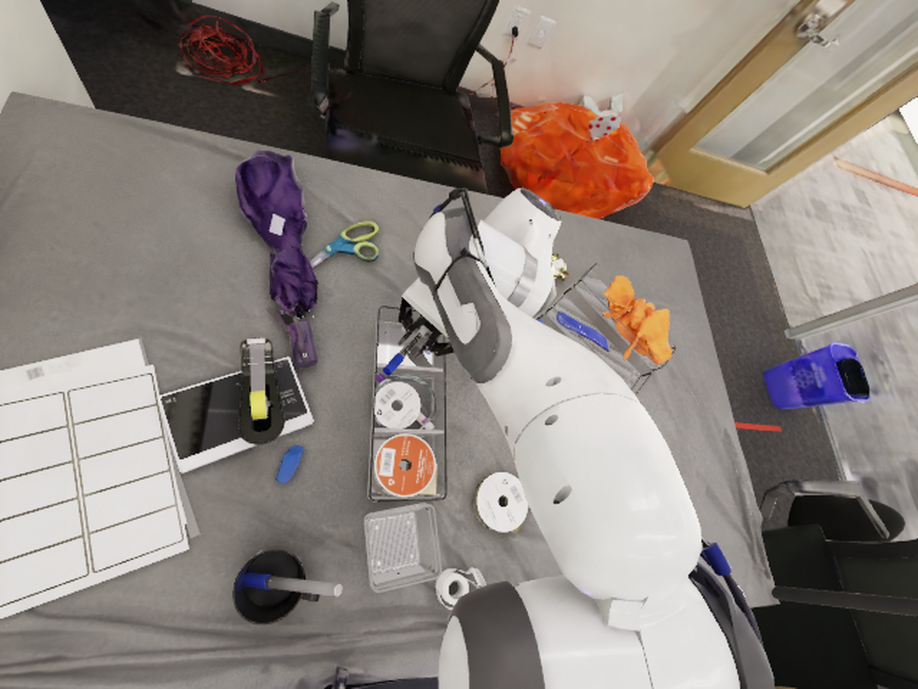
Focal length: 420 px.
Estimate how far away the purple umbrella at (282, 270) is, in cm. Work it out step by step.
True span ≈ 38.7 cm
Edges: (264, 151), (297, 367)
Span in pixels = √((297 - 264)² + (367 - 151)²) = 219 px
Distance from the camera = focal length × true span / span in pixels = 420 × 38.7 / 219 = 74.2 cm
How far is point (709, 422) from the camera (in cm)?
101.2
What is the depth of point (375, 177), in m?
0.918
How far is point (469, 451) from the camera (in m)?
0.781
